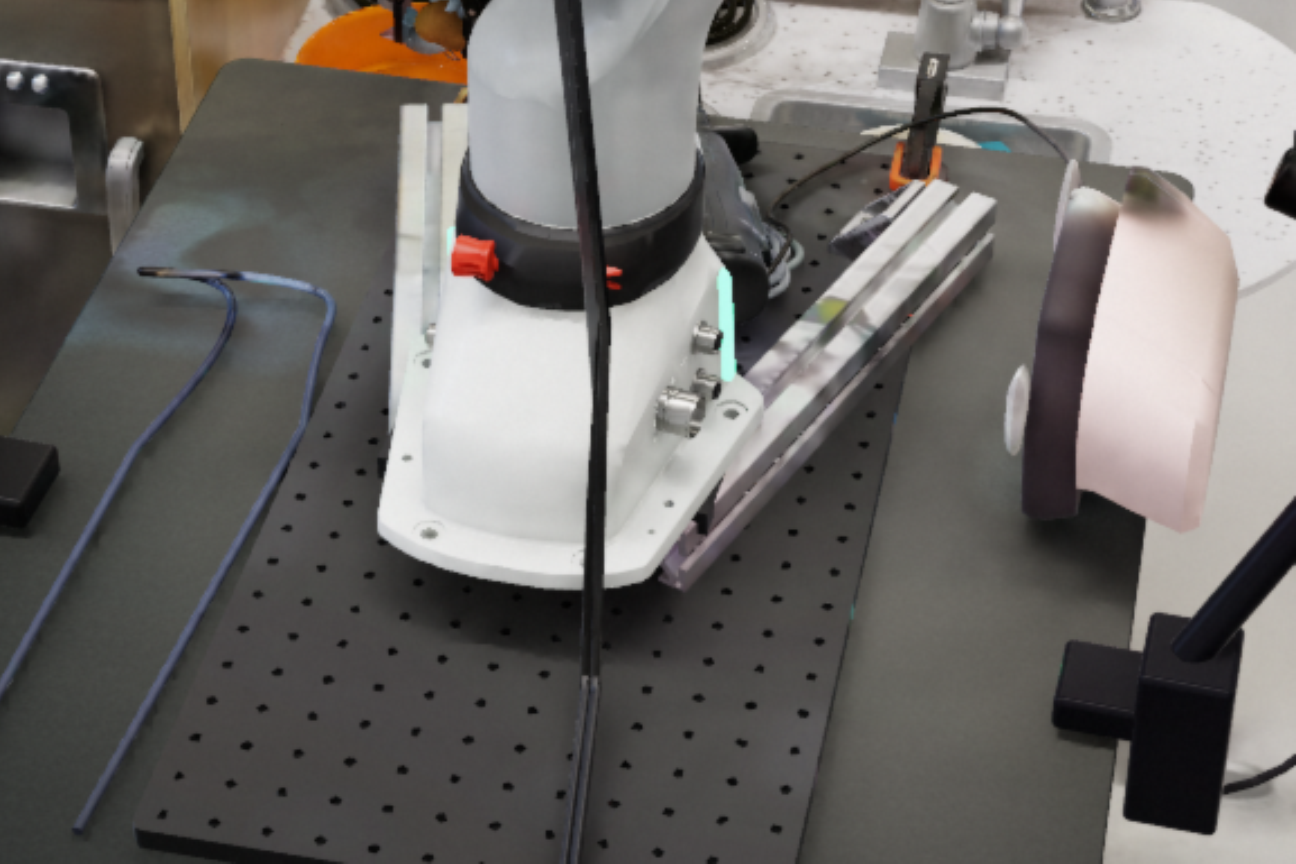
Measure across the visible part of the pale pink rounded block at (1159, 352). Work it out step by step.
Physical size ≈ 9.4 cm
Endpoints: (1035, 334), (1228, 363)
Size in pixels = √((1228 - 1035)² + (363 - 334)²) = 195 px
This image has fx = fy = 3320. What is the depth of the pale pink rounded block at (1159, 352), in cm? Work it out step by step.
Depth = focal length × physical size / size in pixels = 3320 × 9.4 / 195 = 160.0 cm
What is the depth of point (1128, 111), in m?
2.358
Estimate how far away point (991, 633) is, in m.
1.634
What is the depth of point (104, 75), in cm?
225.1
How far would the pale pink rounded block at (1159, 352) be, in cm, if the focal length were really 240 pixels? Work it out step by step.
Depth = focal length × physical size / size in pixels = 240 × 9.4 / 195 = 11.6 cm
